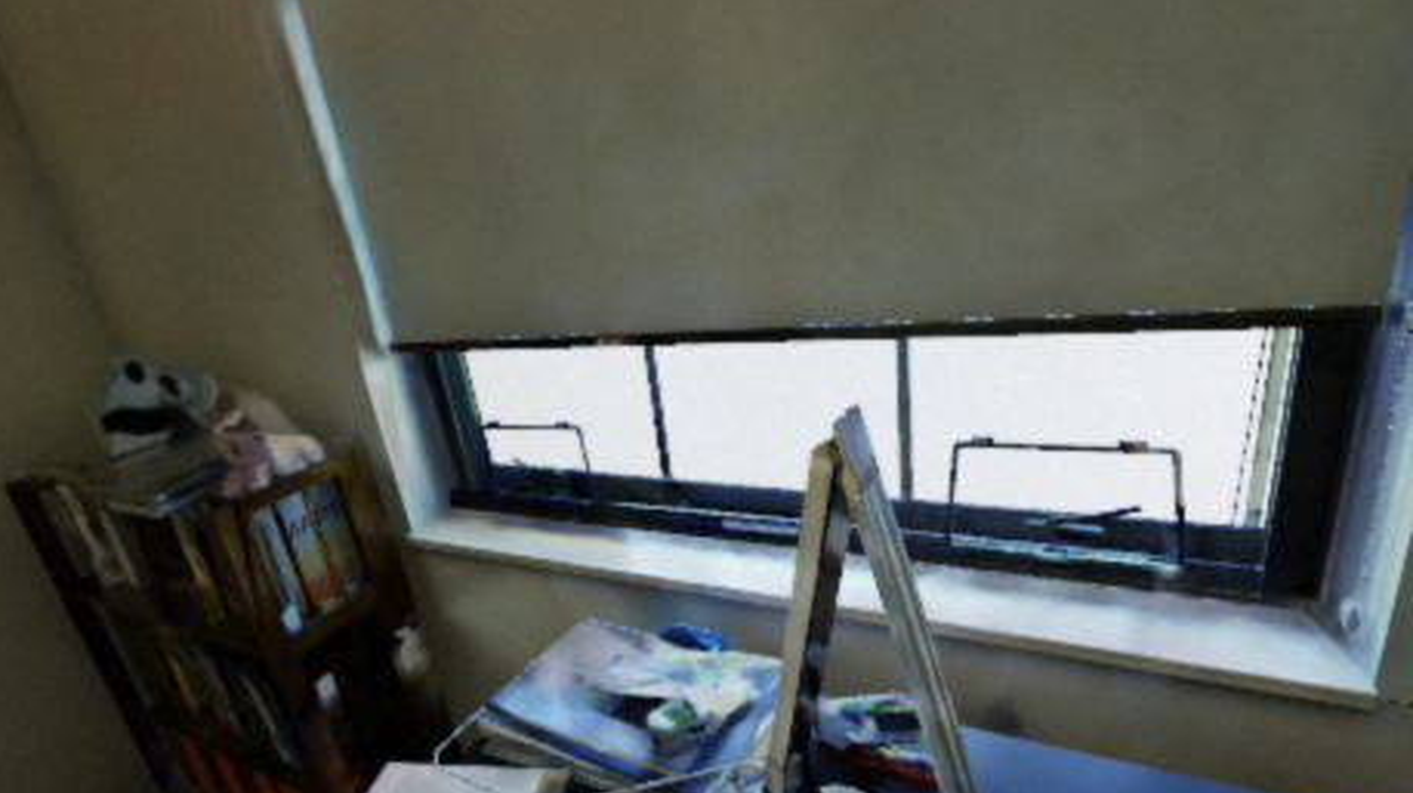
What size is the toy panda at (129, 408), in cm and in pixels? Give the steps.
Actual size ≈ 16.3 cm
Endpoints: (112, 355), (142, 446)
Size in the image = sqrt((142 - 112)^2 + (446 - 355)^2) = 96 px
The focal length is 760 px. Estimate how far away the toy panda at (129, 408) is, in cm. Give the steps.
Depth = focal length * actual size / size in the image = 760 * 16.3 / 96 = 129.0 cm
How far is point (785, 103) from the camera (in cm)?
80.9
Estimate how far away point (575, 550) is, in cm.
120.3
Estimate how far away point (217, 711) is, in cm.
163.9
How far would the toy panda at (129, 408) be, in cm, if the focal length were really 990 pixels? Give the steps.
Depth = focal length * actual size / size in the image = 990 * 16.3 / 96 = 168.1 cm
